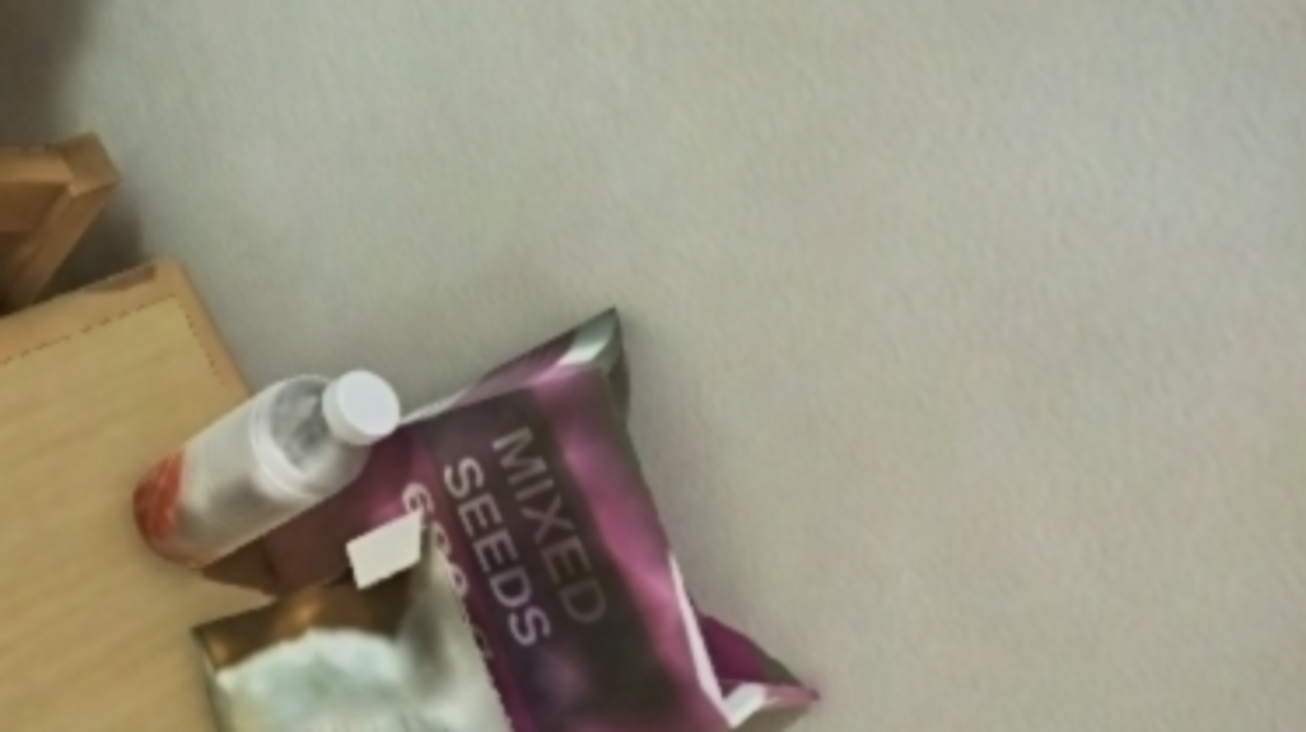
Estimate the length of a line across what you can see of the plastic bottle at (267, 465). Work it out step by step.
True size: about 6.6 cm
Opposite edges: (231, 411), (300, 514)
Size in the image = sqrt((300 - 231)^2 + (514 - 411)^2) = 124 px
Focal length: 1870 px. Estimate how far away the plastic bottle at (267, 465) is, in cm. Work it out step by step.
Depth = focal length * true size / size in the image = 1870 * 6.6 / 124 = 99.5 cm
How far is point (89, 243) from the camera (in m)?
1.208
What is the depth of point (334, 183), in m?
1.046
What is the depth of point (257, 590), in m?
1.110
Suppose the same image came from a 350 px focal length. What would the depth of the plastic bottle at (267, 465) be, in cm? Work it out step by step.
Depth = focal length * true size / size in the image = 350 * 6.6 / 124 = 18.6 cm
